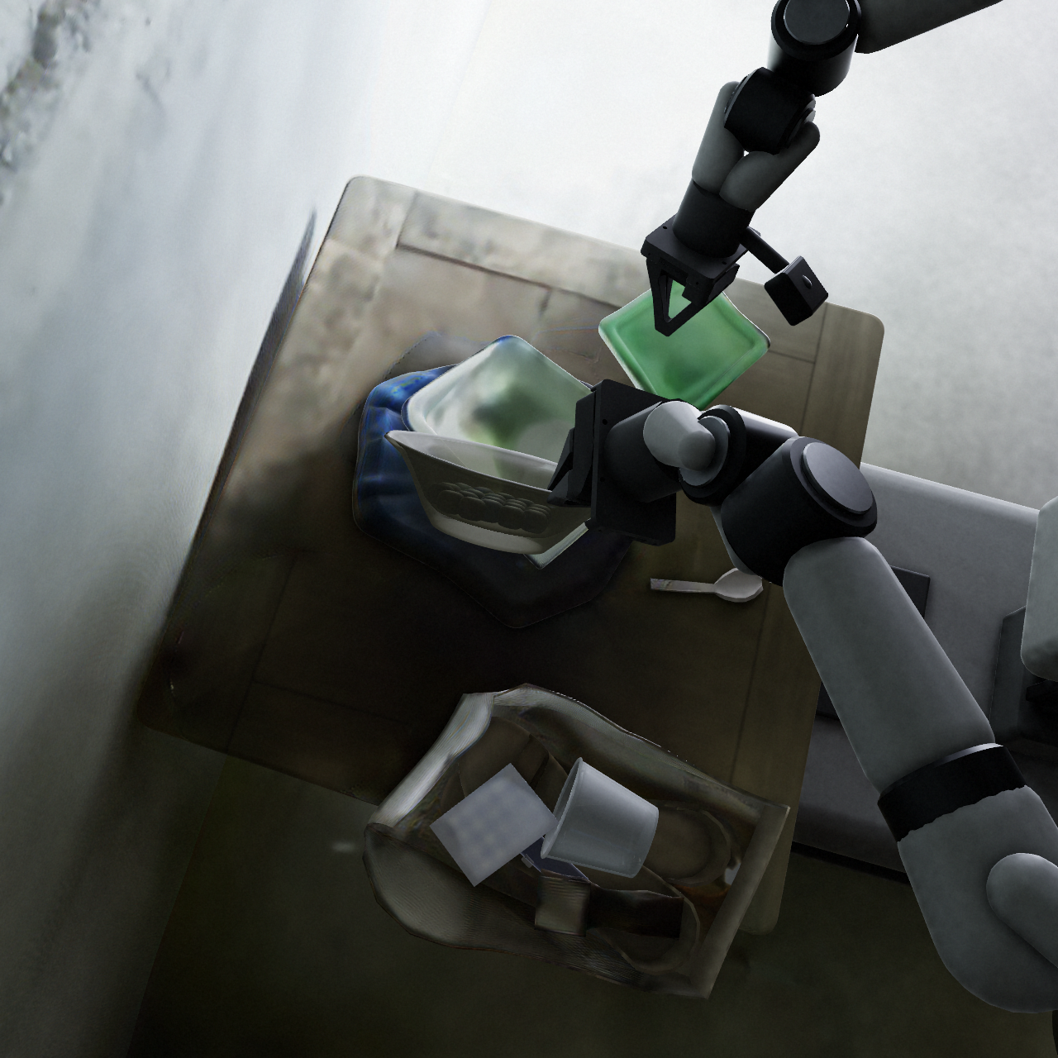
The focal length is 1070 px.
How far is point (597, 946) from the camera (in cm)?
91.4
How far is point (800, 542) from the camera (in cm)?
54.3
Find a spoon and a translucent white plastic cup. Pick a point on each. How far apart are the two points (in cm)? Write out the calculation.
Spoon: pixel (742, 591), depth ≈ 101.9 cm
Translucent white plastic cup: pixel (609, 837), depth ≈ 84.7 cm
Gap across the image ≈ 23.2 cm
Depth gap = 101.9 - 84.7 = 17.2 cm
Total distance = √(gap across the image² + depth gap²) = √(23.2² + 17.2²) = 28.9 cm
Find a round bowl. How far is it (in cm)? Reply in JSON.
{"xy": [469, 496], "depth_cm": 80.0}
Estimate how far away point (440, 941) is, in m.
0.85
